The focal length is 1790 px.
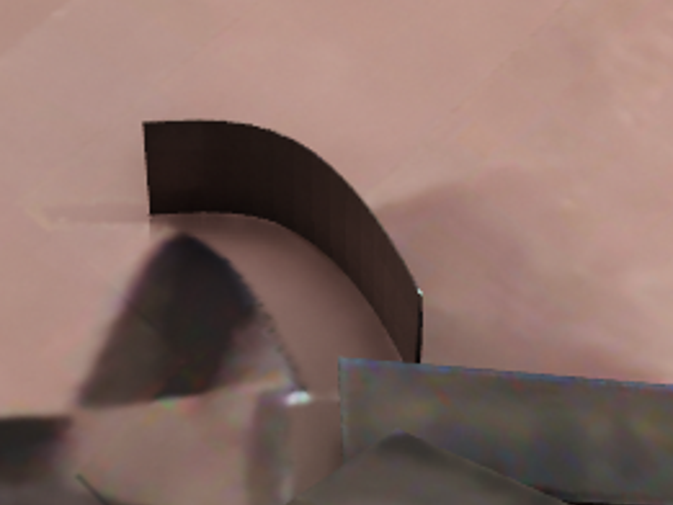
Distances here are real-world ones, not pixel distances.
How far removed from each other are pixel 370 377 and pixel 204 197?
0.175ft

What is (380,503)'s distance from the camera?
244 millimetres

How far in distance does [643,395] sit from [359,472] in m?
0.055

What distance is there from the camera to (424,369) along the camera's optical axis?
0.903ft

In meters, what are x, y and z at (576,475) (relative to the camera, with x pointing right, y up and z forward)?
(0.036, -0.033, 0.266)

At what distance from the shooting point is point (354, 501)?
0.801ft

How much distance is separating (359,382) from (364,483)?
0.028 m

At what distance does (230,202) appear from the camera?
12.15 inches

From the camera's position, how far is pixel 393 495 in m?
0.245

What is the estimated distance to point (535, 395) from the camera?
0.275 m

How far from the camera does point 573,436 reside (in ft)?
0.890

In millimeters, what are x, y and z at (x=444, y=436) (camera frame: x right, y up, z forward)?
(16, -27, 267)

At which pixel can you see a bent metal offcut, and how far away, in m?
[184,158], 0.301 m

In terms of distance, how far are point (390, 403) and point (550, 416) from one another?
2.5 centimetres

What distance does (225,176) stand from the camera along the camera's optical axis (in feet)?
0.998
